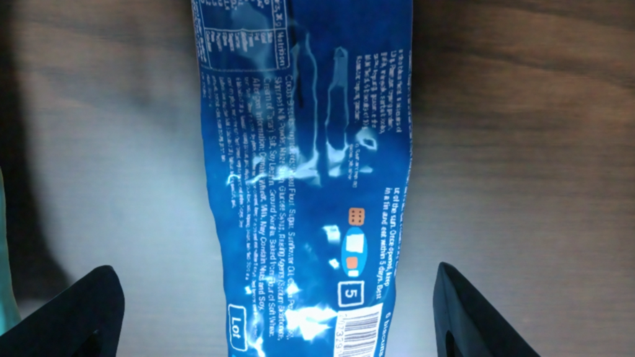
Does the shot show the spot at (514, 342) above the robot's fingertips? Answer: No.
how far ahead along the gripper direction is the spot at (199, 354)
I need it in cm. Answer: 2.8 cm from the fingertips.
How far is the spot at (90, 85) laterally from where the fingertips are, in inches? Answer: 2.3 in left or so.
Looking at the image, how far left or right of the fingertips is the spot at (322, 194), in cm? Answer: 1.2 cm right to line up with the spot at (322, 194).
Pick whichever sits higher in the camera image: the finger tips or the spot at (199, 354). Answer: The finger tips are higher in the camera image.
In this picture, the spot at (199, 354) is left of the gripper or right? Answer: Looks like left.
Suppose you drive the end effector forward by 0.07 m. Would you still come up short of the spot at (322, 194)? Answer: no
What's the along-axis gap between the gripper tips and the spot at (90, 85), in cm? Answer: The spot at (90, 85) is 5.4 cm ahead.
